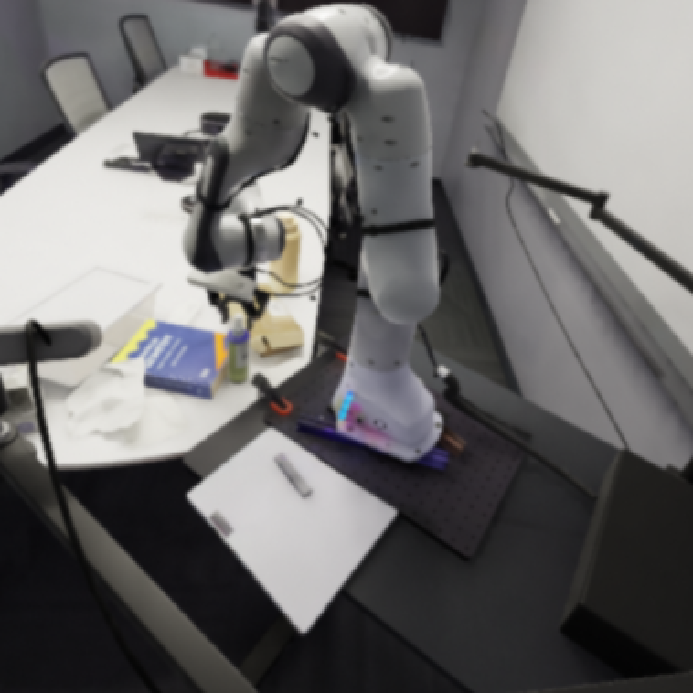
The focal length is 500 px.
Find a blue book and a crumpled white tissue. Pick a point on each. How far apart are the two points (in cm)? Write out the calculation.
Blue book: at (176, 362), depth: about 118.5 cm
Crumpled white tissue: at (119, 395), depth: about 108.7 cm
Gap in the image plane: about 9.8 cm
Depth gap = 118.5 - 108.7 = 9.8 cm
Total distance = sqrt(gap in the image plane^2 + depth gap^2) = sqrt(9.8^2 + 9.8^2) = 13.9 cm
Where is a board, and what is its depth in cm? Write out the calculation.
Pixel: (282, 492)
Opposite edges: (215, 470), (351, 574)
Size in pixels = sqrt((351 - 215)^2 + (574 - 470)^2) = 171 px
Real size: about 28.5 cm
Distance = focal length * real size / size in pixels = 500 * 28.5 / 171 = 83.3 cm
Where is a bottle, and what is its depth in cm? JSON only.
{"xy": [236, 361], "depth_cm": 117.9}
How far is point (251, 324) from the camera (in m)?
1.135
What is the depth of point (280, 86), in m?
0.623
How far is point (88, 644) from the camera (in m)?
1.329
